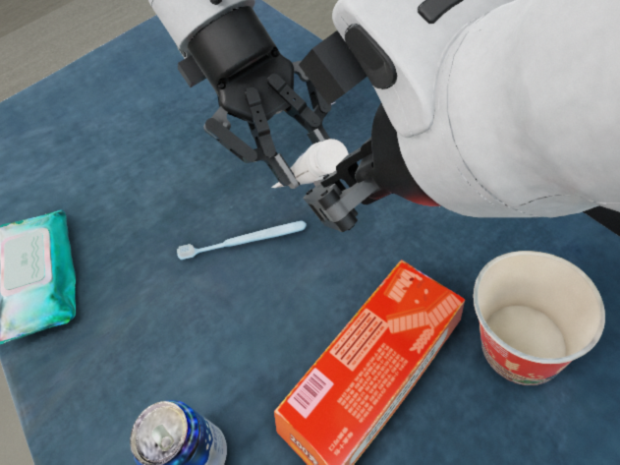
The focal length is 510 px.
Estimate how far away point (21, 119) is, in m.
0.995
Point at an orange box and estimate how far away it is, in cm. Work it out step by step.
Position in the image: (410, 339)
Opposite edges: (298, 455), (441, 285)
Size in the image = √((441 - 298)² + (455 - 285)²) = 222 px
Actual size ≈ 23.2 cm
Distance from the camera = focal length · actual size / size in the image = 510 · 23.2 / 222 = 53.3 cm
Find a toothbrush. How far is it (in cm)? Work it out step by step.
Position in the image: (243, 239)
Opposite edges: (177, 253), (304, 223)
Size in the image = √((304 - 177)² + (253 - 223)²) = 130 px
Actual size ≈ 18.0 cm
Distance from the camera = focal length · actual size / size in the image = 510 · 18.0 / 130 = 70.6 cm
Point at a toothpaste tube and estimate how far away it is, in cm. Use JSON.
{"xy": [303, 162], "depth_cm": 47.5}
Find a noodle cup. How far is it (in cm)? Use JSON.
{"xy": [543, 301], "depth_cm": 55.9}
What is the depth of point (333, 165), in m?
0.440
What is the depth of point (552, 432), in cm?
50.9
